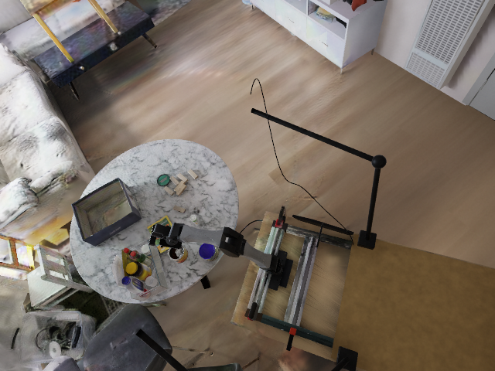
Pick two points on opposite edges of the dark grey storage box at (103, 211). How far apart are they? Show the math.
True size ≈ 29.6 cm
Opposite edges: (92, 191), (117, 233)
Apparent size = √((117 - 92)² + (233 - 191)²) = 49 px
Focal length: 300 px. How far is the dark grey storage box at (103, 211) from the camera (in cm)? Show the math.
Depth = focal length × true size / apparent size = 300 × 29.6 / 49 = 181.2 cm
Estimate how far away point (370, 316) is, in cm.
138.9
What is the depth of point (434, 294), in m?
1.39
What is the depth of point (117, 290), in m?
1.60
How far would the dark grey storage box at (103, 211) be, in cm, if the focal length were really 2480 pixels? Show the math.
Depth = focal length × true size / apparent size = 2480 × 29.6 / 49 = 1498.1 cm
